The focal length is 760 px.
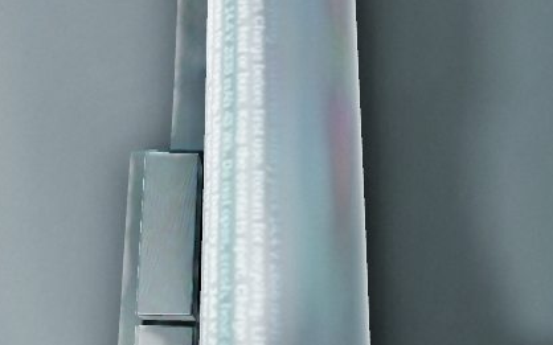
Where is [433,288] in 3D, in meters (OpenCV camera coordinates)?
(0.026, 0.020, 0.128)

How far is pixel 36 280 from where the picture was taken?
128mm

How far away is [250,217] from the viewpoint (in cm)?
10.6

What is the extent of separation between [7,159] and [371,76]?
66 mm

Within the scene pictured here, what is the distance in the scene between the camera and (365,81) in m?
0.138

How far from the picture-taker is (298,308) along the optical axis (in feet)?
0.335

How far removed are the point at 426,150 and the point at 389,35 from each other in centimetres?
2.3

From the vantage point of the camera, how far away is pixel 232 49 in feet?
0.374

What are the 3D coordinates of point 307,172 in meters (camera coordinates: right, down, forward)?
(0.004, 0.000, 0.108)

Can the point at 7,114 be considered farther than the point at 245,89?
Yes

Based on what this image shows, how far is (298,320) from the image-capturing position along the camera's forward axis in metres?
0.102

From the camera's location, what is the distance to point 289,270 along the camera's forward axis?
0.103 meters

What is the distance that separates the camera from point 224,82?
11.3cm

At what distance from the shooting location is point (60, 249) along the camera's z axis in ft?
0.424

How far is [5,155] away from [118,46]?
0.091 feet

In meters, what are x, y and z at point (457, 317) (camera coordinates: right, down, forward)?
(0.030, 0.024, 0.127)

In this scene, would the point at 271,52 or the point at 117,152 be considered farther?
the point at 117,152

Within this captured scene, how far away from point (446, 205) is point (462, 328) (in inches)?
0.82

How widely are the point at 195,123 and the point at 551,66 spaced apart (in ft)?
0.217

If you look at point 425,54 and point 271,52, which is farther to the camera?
point 425,54
